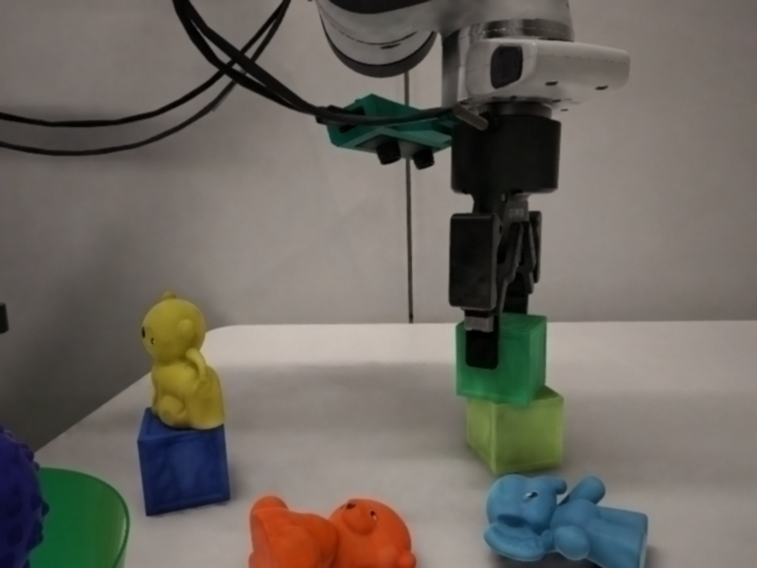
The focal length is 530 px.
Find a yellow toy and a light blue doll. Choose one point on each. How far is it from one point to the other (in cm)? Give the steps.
Yellow toy: at (184, 366), depth ≈ 35.1 cm
Light blue doll: at (623, 532), depth ≈ 27.4 cm
Difference in the image plane ≈ 26.6 cm
Depth difference = 35.1 - 27.4 = 7.7 cm
Total distance = √(difference in the image plane² + depth difference²) = √(26.6² + 7.7²) = 27.7 cm
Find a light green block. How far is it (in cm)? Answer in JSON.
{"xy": [512, 427], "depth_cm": 37.8}
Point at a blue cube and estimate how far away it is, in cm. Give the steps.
Pixel: (163, 450)
Edge pixels: (140, 462), (226, 455)
Size in the image = √((226 - 140)² + (462 - 455)²) = 86 px
True size ≈ 5.3 cm
Depth = focal length × true size / size in the image = 530 × 5.3 / 86 = 32.7 cm
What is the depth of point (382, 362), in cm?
64.7
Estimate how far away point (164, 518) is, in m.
0.341
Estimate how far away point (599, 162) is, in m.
0.783
